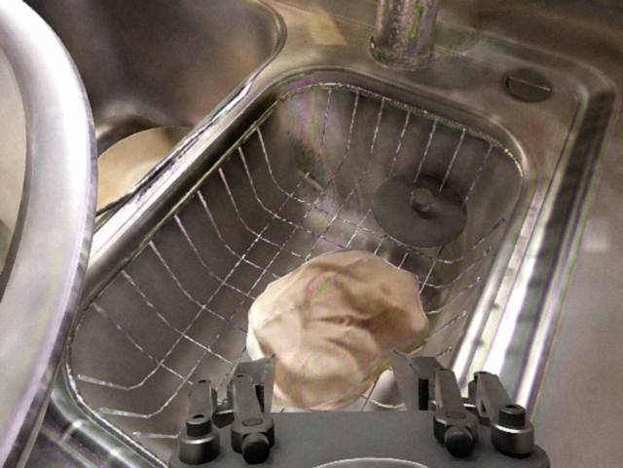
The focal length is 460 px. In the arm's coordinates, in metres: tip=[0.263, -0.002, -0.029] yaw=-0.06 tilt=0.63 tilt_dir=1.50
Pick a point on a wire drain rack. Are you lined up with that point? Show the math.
Wire drain rack: at (169, 214)
Spot straight below the gripper: (329, 392)
Error right in the picture ~ -0.097 m
Error up in the picture ~ 0.095 m
Picture right, in the arm's axes = (cos(yaw), sin(yaw)) = (cos(-0.06), sin(-0.06)) = (0.998, -0.060)
Picture up, in the arm's axes = (-sin(yaw), cos(yaw)) = (0.060, 0.998)
Move = error right * picture right + error up * picture up = -0.097 * (0.998, -0.060) + 0.095 * (0.060, 0.998) = (-0.091, 0.101) m
Goal = tip + move = (0.263, -0.002) + (-0.091, 0.101) = (0.172, 0.099) m
Length of the move = sqrt((-0.091)**2 + 0.101**2) = 0.136 m
Lined up (within 0.02 m)? 0.136 >= 0.02, so no
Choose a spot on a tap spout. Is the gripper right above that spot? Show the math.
Tap spout: at (397, 47)
Spot straight below the gripper: (329, 392)
Error right in the picture ~ 0.062 m
Error up in the picture ~ 0.236 m
Picture right, in the arm's axes = (cos(yaw), sin(yaw)) = (cos(-0.06), sin(-0.06)) = (0.998, -0.060)
Picture up, in the arm's axes = (-sin(yaw), cos(yaw)) = (0.060, 0.998)
Move = error right * picture right + error up * picture up = 0.062 * (0.998, -0.060) + 0.236 * (0.060, 0.998) = (0.076, 0.232) m
Goal = tip + move = (0.263, -0.002) + (0.076, 0.232) = (0.339, 0.230) m
Length of the move = sqrt(0.076**2 + 0.232**2) = 0.244 m
Lined up (within 0.02 m)? 0.244 >= 0.02, so no
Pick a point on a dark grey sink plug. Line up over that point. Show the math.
Dark grey sink plug: at (412, 219)
Spot straight below the gripper: (329, 392)
Error right in the picture ~ 0.071 m
Error up in the picture ~ 0.132 m
Picture right, in the arm's axes = (cos(yaw), sin(yaw)) = (cos(-0.06), sin(-0.06)) = (0.998, -0.060)
Picture up, in the arm's axes = (-sin(yaw), cos(yaw)) = (0.060, 0.998)
Move = error right * picture right + error up * picture up = 0.071 * (0.998, -0.060) + 0.132 * (0.060, 0.998) = (0.079, 0.127) m
Goal = tip + move = (0.263, -0.002) + (0.079, 0.127) = (0.342, 0.125) m
Length of the move = sqrt(0.079**2 + 0.127**2) = 0.150 m
Lined up before moving (within 0.02 m)? 0.150 >= 0.02, so no
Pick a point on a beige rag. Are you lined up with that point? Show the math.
Beige rag: at (311, 316)
Spot straight below the gripper: (329, 392)
Error right in the picture ~ -0.010 m
Error up in the picture ~ 0.046 m
Picture right, in the arm's axes = (cos(yaw), sin(yaw)) = (cos(-0.06), sin(-0.06)) = (0.998, -0.060)
Picture up, in the arm's axes = (-sin(yaw), cos(yaw)) = (0.060, 0.998)
Move = error right * picture right + error up * picture up = -0.010 * (0.998, -0.060) + 0.046 * (0.060, 0.998) = (-0.007, 0.047) m
Goal = tip + move = (0.263, -0.002) + (-0.007, 0.047) = (0.256, 0.045) m
Length of the move = sqrt((-0.007)**2 + 0.047**2) = 0.048 m
Lined up (within 0.02 m)? 0.048 >= 0.02, so no
